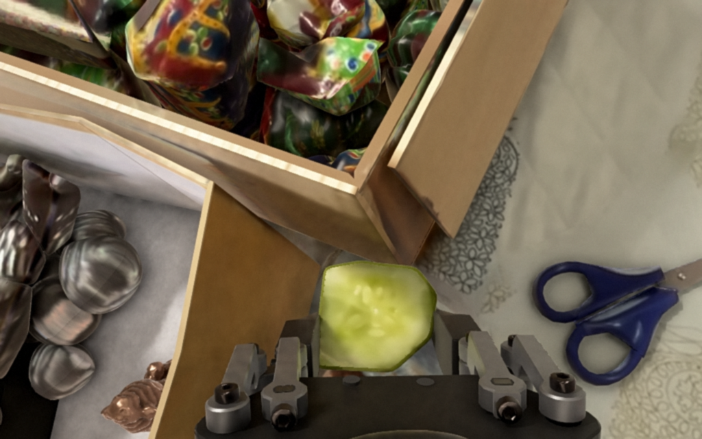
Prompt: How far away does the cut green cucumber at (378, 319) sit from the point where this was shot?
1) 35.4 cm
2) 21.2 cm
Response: 2

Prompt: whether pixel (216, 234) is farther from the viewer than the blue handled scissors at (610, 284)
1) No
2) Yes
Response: 1

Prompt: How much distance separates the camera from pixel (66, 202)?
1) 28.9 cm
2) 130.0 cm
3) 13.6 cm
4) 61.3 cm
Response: 1

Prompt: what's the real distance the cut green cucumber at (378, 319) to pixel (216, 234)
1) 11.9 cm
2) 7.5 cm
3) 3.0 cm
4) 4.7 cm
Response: 2

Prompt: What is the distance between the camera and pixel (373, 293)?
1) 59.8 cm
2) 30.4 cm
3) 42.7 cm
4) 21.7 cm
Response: 4

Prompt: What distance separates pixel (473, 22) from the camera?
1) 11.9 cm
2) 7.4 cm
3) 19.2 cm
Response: 3

